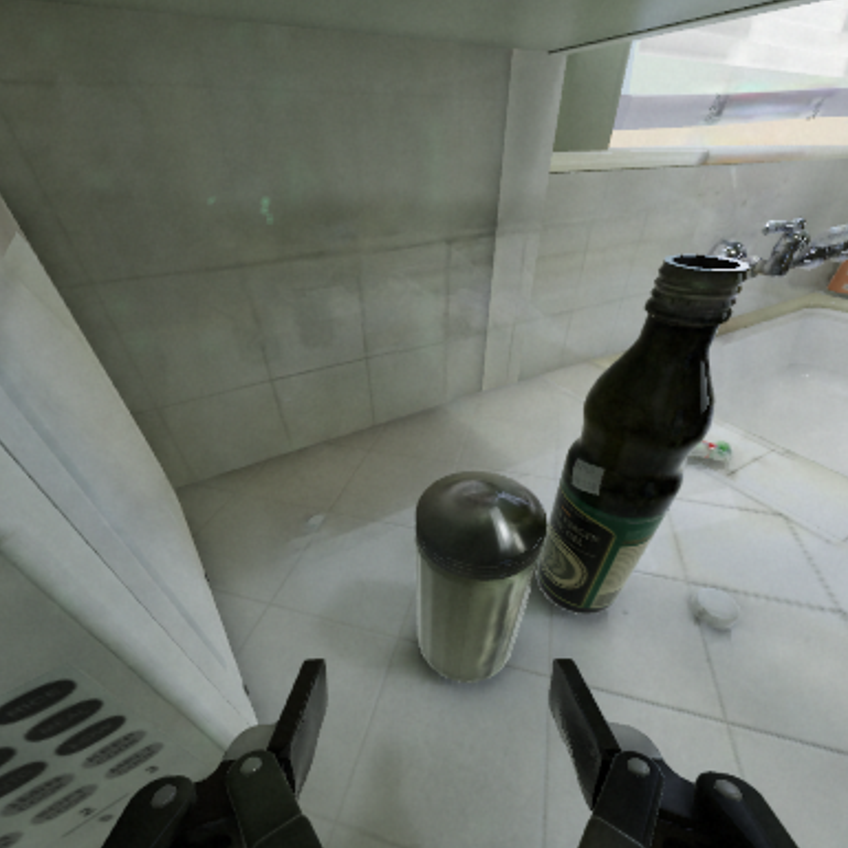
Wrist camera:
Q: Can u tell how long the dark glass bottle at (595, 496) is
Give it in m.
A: Best guess, 0.229 m.
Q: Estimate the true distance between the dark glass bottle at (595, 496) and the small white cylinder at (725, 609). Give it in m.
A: My estimate is 0.166 m.
